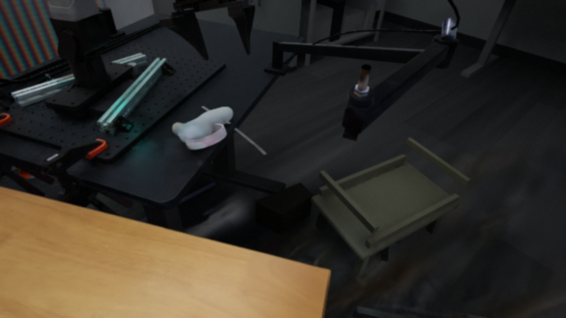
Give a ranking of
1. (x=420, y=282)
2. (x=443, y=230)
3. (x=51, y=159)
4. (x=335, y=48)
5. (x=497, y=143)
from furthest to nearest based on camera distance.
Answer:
(x=497, y=143) → (x=443, y=230) → (x=420, y=282) → (x=335, y=48) → (x=51, y=159)

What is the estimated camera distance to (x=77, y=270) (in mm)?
410

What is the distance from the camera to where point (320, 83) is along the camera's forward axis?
2466mm

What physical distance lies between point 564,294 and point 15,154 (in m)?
1.754

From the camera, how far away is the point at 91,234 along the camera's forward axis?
453mm

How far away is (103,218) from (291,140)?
145.2cm

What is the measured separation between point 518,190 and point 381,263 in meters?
0.937

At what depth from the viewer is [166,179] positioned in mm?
548

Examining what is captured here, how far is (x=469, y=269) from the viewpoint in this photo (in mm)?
1280

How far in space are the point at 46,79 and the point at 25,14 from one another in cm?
95.6

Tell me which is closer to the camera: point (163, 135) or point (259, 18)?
point (163, 135)

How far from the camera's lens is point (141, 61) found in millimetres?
843

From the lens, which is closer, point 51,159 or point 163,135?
point 51,159

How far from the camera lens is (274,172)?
1.660 m

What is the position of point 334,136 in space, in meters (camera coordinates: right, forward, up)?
(0.310, 1.935, 0.136)

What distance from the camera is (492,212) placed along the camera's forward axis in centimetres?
152.2

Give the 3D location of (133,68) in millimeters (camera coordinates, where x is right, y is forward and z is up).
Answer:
(-357, 763, 215)
